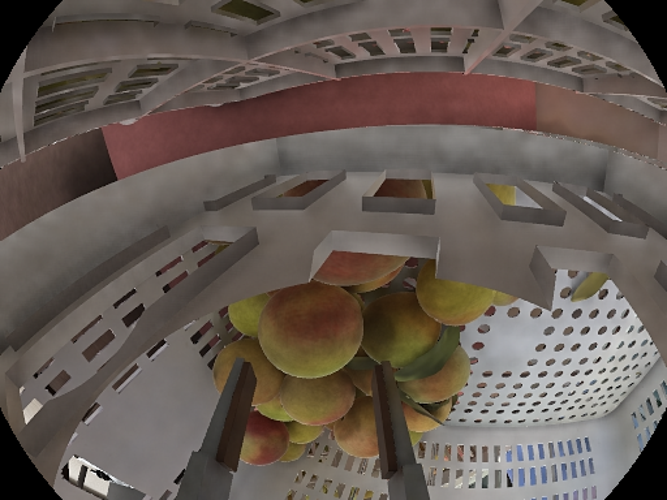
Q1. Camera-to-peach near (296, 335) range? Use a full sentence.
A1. The image puts the peach near (296, 335) at a depth of 4.0 in.

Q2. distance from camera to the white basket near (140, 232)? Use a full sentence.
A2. Looking through the camera, the white basket near (140, 232) is about 1.1 in away.

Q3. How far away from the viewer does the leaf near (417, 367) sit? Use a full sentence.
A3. The z-distance from the camera to the leaf near (417, 367) is 5.6 in.

